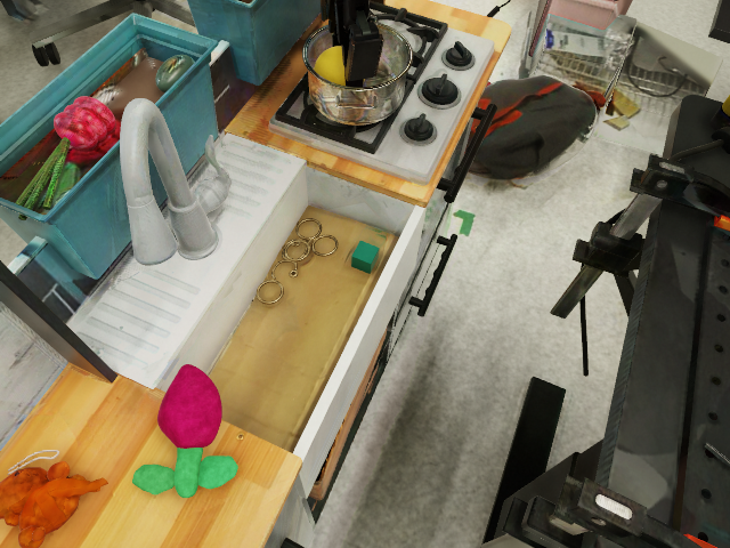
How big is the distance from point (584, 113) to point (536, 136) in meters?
0.177

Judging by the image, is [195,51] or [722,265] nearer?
[722,265]

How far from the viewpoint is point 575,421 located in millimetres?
1097

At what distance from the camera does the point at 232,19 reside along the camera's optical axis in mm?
595

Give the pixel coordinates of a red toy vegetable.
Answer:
[72, 127]

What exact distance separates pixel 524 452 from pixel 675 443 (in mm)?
724

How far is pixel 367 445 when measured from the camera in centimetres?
105.4

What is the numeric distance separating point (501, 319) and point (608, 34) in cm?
91.9

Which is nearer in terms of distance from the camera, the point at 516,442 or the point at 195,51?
the point at 195,51

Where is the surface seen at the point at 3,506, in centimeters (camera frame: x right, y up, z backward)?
(-28.4, -18.2, -42.3)

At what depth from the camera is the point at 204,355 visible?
0.614m

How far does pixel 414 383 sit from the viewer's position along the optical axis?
3.691ft

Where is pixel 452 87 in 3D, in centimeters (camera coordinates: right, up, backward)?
(11.5, 24.7, -71.3)

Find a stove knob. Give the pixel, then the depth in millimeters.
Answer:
(436, 94), 705 millimeters

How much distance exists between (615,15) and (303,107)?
1264mm

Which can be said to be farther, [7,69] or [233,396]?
[7,69]

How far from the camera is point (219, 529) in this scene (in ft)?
1.481

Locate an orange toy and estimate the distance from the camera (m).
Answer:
(54, 492), 0.423 m

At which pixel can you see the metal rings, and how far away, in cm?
(264, 301), 67.0 cm

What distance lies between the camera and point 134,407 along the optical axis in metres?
0.501

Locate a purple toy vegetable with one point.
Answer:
(193, 425)

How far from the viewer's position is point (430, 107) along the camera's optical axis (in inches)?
27.92
